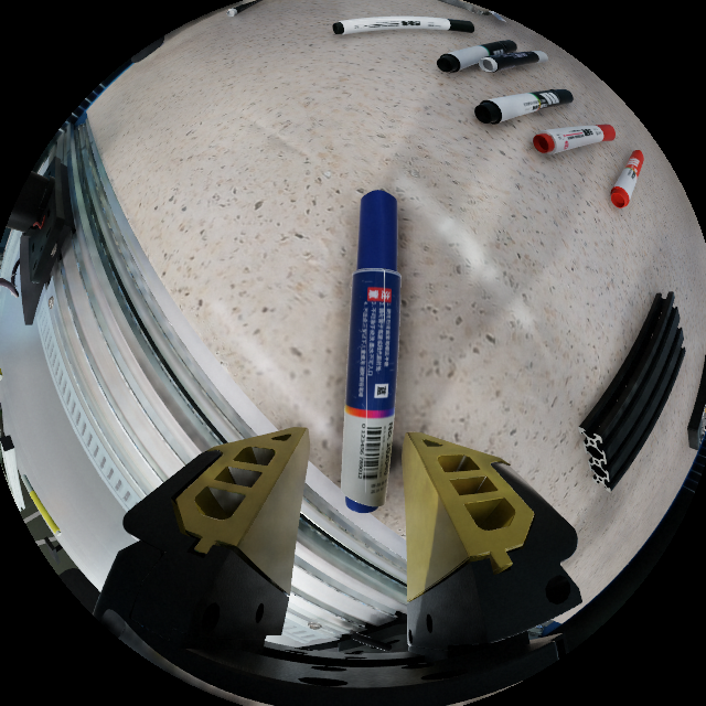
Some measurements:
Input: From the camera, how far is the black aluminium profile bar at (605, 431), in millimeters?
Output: Somewhere near 83 mm.
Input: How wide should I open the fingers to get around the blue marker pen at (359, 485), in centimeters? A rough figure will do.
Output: The blue marker pen at (359, 485): about 2 cm.
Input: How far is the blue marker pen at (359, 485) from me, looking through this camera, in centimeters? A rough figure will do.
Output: It's about 9 cm away.
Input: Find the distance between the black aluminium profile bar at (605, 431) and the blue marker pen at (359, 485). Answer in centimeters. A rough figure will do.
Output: They're about 13 cm apart.
